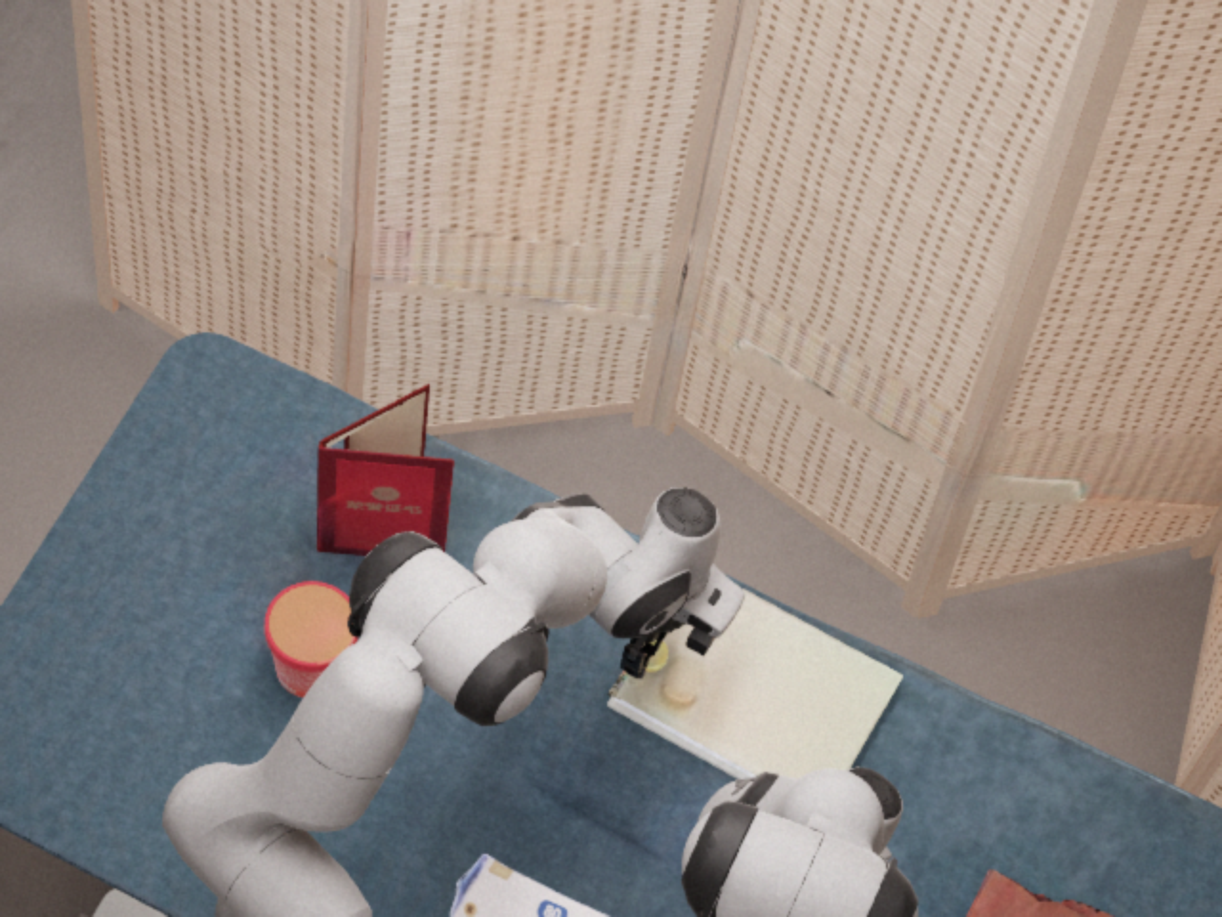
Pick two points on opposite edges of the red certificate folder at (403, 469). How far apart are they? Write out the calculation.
True size ~ 16.1 cm
Endpoints: (316, 469), (452, 469)
Apparent size = 452 - 316 = 136 px
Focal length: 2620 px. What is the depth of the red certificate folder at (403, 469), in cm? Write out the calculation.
Distance from the camera = focal length * true size / apparent size = 2620 * 16.1 / 136 = 310.2 cm
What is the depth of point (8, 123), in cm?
446.2
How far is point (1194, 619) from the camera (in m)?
4.20
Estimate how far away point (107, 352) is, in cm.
424.5
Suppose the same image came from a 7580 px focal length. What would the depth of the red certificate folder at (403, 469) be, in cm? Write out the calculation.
Distance from the camera = focal length * true size / apparent size = 7580 * 16.1 / 136 = 897.3 cm
